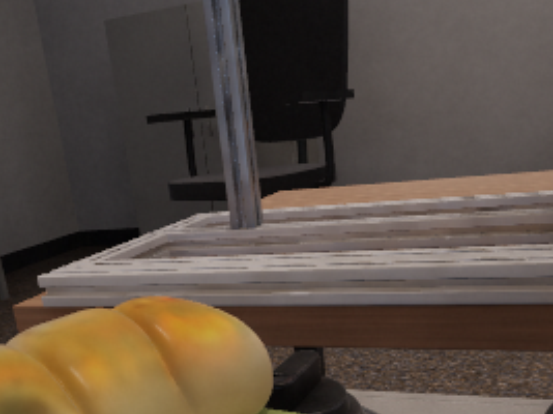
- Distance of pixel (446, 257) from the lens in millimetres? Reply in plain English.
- From the viewpoint of this photo, pixel (446, 257) is 309 millimeters away.
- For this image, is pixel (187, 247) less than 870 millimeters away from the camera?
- Yes
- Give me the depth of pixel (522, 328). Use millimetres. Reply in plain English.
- Looking through the camera, pixel (522, 328) is about 291 millimeters away.
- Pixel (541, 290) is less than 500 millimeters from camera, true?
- Yes
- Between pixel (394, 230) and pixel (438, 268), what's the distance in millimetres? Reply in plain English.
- Pixel (394, 230) and pixel (438, 268) sit about 137 millimeters from each other.
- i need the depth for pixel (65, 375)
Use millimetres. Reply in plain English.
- Seen from the camera, pixel (65, 375) lies at a depth of 74 millimeters.
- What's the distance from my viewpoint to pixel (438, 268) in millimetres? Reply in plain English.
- The range from the camera to pixel (438, 268) is 295 millimeters.
